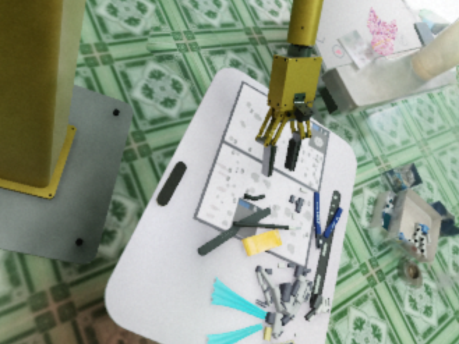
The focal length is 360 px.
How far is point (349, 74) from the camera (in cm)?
110.4
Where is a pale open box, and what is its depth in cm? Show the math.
Location: (380, 209)
Edge pixels: (377, 195), (391, 251)
Size in the image = √((391 − 377)² + (251 − 195)²) = 58 px
True size ≈ 20.2 cm
Distance = focal length × true size ÷ size in the image = 360 × 20.2 ÷ 58 = 125.4 cm
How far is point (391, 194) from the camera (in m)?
1.265
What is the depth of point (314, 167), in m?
0.844
